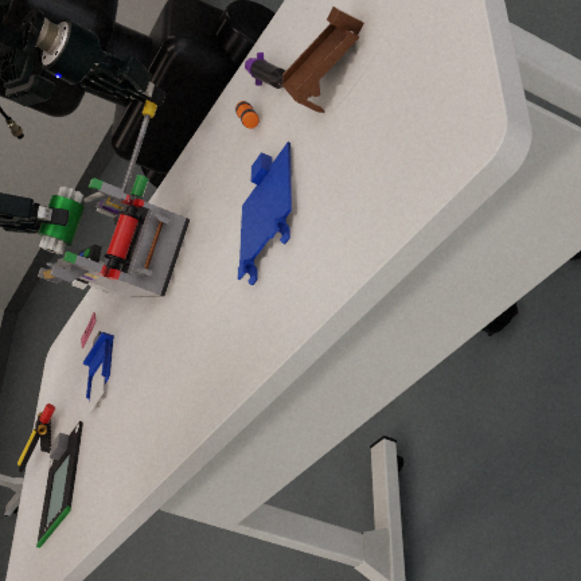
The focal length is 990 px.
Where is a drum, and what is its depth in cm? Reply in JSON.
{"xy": [71, 203], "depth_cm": 134.2}
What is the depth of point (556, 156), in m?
1.05
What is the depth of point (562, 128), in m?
1.02
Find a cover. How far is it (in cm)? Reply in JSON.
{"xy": [270, 183], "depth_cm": 110.4}
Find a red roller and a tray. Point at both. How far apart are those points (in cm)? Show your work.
Red roller: pixel (119, 236), depth: about 133.0 cm
Tray: pixel (307, 78), depth: about 103.0 cm
Offset across the image: about 26.9 cm
Depth offset = 133.0 - 103.0 = 30.0 cm
Distance = sqrt(offset across the image^2 + depth offset^2) = sqrt(26.9^2 + 30.0^2) = 40.3 cm
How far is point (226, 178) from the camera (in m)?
1.28
